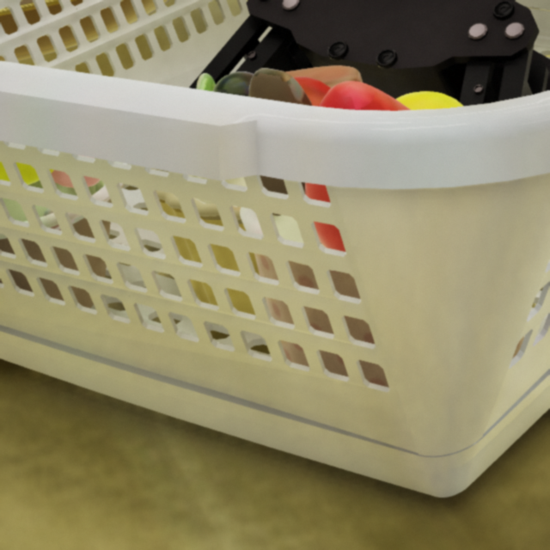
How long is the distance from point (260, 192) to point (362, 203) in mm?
24

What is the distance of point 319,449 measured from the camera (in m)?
0.37

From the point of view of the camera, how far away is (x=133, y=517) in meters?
0.37

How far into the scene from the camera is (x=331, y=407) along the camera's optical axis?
1.182 ft

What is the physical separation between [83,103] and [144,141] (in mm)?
16

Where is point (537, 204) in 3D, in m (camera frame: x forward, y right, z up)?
(0.312, 0.049, 0.013)

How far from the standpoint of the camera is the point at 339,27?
1.538 ft

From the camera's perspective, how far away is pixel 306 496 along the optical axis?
0.37 m

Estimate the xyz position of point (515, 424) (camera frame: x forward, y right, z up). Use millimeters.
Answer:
(376, 54, -34)

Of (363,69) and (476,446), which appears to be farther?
(363,69)

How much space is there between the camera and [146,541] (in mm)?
363

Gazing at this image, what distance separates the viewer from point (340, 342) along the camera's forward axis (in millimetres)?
341

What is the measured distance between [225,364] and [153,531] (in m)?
0.04

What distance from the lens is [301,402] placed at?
1.199 feet

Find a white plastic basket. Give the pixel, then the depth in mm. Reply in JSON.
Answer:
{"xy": [436, 256], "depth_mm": 314}

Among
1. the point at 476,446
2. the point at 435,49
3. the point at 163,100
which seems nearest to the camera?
the point at 163,100

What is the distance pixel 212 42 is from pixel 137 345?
0.20 meters

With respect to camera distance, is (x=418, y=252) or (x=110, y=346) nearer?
(x=418, y=252)
